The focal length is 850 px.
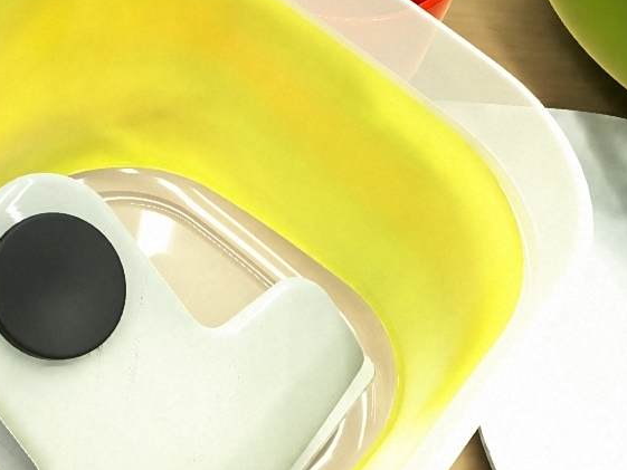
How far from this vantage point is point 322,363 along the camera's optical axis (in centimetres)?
15.8

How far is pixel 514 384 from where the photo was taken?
0.616 ft

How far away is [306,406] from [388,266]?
36 millimetres

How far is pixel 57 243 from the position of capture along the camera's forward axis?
123mm

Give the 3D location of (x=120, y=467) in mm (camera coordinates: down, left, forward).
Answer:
(35, 29, 125)

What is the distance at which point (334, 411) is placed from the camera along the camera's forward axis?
0.16 meters

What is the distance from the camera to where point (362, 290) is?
0.18m

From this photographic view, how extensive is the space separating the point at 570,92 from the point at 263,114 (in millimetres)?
131

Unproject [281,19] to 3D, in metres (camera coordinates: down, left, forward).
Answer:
(-0.040, 0.006, 0.159)

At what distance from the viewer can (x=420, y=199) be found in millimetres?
160

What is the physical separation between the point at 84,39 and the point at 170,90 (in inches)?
0.90

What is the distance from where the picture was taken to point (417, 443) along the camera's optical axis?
111 mm

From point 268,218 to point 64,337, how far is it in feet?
0.25

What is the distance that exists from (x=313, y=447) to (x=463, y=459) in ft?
0.14

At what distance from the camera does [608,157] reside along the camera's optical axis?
0.24m

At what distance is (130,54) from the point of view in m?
0.17

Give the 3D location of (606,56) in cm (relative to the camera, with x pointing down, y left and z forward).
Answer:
(-4.9, -8.0, 24.0)
